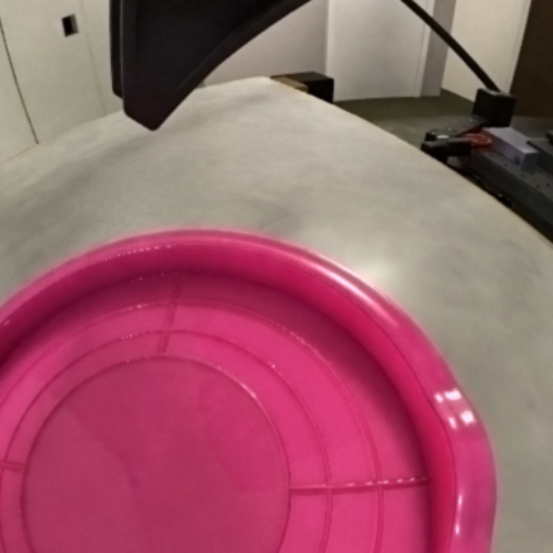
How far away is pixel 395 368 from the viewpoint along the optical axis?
97mm

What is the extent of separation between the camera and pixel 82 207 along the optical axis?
347 mm

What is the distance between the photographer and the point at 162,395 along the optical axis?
0.340 ft

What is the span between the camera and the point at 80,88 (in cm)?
151.4

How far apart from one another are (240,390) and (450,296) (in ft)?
0.578

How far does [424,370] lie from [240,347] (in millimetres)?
56

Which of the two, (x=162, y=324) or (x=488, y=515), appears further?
(x=162, y=324)

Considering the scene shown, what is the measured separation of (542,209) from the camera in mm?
343

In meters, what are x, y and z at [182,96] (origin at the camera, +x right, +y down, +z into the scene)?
(-0.028, -0.054, 0.101)

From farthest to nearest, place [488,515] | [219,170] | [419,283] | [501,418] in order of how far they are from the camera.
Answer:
1. [219,170]
2. [419,283]
3. [501,418]
4. [488,515]

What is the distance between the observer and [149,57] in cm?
8.9

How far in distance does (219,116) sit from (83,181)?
210 millimetres

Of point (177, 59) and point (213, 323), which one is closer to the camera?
point (177, 59)

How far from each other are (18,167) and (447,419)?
654 millimetres

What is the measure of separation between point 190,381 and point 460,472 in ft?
0.258

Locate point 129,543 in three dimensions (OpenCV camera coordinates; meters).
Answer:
(-0.040, 0.064, 0.071)

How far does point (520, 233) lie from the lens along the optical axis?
281mm

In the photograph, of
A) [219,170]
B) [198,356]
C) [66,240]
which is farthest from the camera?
[219,170]

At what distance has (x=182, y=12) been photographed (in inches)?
3.30

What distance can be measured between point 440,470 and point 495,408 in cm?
12.4

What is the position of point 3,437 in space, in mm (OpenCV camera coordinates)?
(-95, 47, 94)

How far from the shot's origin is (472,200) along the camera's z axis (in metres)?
0.317
